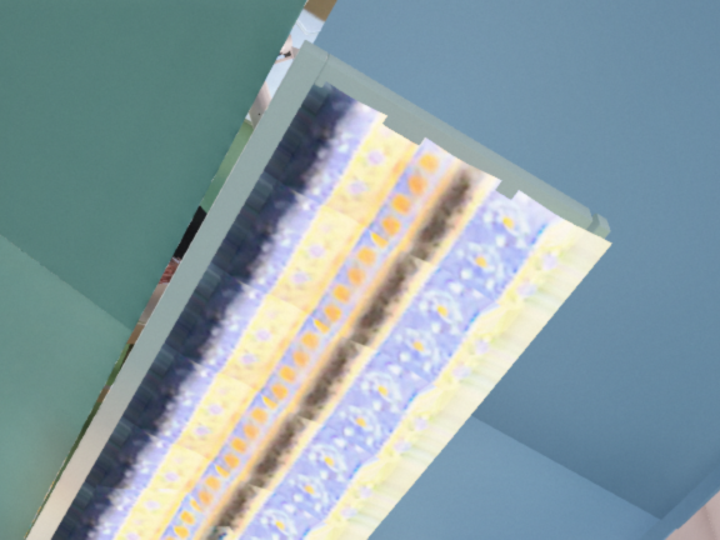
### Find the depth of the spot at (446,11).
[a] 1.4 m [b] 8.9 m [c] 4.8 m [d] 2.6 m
a

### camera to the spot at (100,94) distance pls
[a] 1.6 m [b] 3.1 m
a

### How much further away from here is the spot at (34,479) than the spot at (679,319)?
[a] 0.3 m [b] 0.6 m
a

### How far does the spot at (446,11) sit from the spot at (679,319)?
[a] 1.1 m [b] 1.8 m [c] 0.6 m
c

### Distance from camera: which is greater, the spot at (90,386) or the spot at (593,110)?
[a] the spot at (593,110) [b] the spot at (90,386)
b

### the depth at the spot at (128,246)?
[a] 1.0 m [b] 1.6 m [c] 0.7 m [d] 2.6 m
b

